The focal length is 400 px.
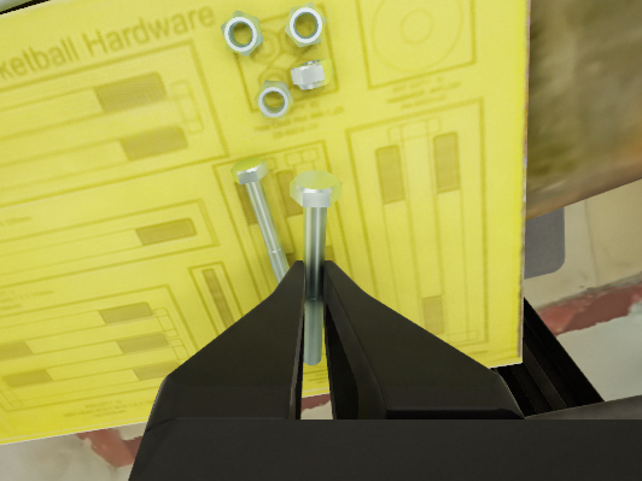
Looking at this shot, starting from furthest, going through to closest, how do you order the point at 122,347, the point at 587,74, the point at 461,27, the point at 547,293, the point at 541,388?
the point at 547,293 > the point at 541,388 > the point at 122,347 > the point at 587,74 > the point at 461,27

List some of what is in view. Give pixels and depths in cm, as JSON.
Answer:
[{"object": "silver nut", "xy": [315, 74], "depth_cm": 13.4}, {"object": "silver bolt", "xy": [257, 168], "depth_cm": 15.2}]

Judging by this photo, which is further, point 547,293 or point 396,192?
point 547,293

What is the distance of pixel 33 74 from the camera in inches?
5.48

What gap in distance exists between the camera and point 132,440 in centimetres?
145.0

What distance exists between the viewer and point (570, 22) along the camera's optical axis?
0.494 ft

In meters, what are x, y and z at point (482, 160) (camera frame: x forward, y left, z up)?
(0.168, -0.066, 0.034)

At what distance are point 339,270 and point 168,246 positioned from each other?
10.0 centimetres

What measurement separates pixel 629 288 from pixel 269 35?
1371mm

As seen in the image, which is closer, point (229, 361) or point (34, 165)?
point (229, 361)

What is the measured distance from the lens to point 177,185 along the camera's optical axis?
0.166m

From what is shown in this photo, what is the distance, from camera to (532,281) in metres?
1.151

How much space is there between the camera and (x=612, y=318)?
4.063 ft

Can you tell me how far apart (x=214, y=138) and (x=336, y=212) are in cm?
6.1

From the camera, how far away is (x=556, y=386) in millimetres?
506

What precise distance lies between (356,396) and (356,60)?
113 millimetres

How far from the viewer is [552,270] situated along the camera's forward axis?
2.851 ft

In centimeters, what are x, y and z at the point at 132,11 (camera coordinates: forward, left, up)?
(13.0, 6.7, 8.1)
